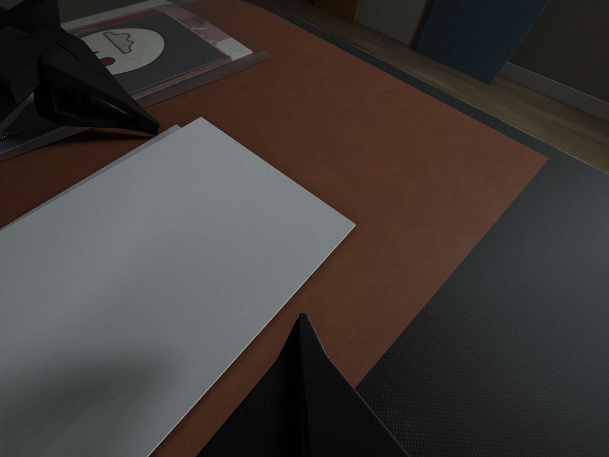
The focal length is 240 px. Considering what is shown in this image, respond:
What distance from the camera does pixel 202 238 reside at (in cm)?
17.9

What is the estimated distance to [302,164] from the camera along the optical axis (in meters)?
0.23

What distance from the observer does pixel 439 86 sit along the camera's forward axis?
1.55m

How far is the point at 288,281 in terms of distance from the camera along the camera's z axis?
0.536ft

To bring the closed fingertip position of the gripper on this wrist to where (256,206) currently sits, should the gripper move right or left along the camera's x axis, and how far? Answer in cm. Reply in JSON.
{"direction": "left", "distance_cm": 3.9}

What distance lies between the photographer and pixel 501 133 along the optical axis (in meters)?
0.26

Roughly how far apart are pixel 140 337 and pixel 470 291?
225 mm

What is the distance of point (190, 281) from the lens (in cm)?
16.3

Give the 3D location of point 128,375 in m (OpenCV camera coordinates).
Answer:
(-0.101, 0.084, 0.135)

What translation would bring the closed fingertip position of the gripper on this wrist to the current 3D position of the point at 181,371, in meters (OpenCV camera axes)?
(-0.070, 0.039, 0.031)

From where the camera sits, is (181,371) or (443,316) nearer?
(181,371)

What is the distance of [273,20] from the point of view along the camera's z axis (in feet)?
1.26

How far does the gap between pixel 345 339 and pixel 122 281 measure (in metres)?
0.15

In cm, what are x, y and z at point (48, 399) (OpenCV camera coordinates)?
(-14.1, 9.4, 12.9)

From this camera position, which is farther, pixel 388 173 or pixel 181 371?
pixel 388 173

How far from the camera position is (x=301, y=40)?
350 millimetres

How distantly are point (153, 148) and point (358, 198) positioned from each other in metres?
0.20

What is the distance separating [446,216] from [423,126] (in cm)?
11.6

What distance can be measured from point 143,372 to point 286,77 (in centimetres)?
32.7

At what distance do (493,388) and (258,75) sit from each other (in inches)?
14.75

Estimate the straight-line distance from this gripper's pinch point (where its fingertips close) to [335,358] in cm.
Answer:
5.8

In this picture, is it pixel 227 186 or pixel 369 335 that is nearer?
pixel 369 335

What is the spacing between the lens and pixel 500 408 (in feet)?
0.46

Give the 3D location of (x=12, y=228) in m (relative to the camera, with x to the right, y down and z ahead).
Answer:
(-0.225, 0.000, 0.182)

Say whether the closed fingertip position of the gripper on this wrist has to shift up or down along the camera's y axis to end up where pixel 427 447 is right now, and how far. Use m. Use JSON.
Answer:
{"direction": "down", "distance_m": 0.076}
